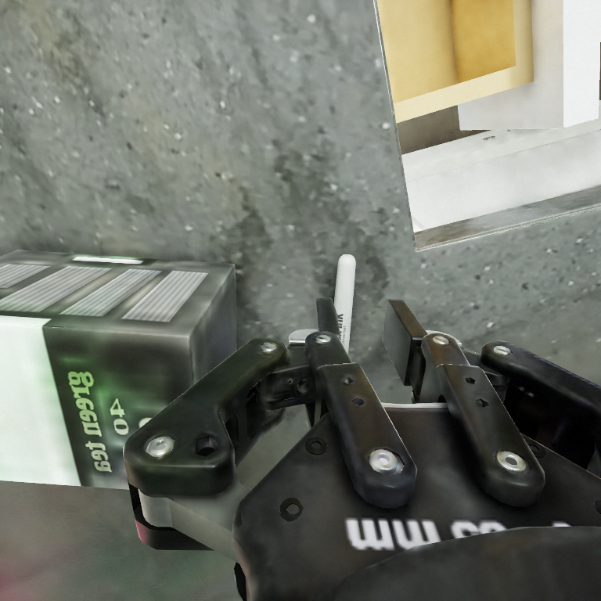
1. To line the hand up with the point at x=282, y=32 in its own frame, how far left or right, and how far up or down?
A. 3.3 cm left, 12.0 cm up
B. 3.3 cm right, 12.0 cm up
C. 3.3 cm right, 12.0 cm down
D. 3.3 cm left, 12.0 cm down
A
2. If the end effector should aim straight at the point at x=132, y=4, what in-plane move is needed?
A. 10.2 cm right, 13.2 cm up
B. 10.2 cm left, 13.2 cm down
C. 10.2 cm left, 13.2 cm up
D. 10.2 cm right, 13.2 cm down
C
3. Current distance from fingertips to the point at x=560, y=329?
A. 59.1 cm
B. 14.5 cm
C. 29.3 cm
B
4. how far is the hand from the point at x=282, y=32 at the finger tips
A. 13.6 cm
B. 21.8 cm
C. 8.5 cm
A
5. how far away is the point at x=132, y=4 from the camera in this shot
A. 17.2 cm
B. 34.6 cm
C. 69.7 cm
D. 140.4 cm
A
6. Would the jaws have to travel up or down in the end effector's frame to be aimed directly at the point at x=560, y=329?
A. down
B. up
A
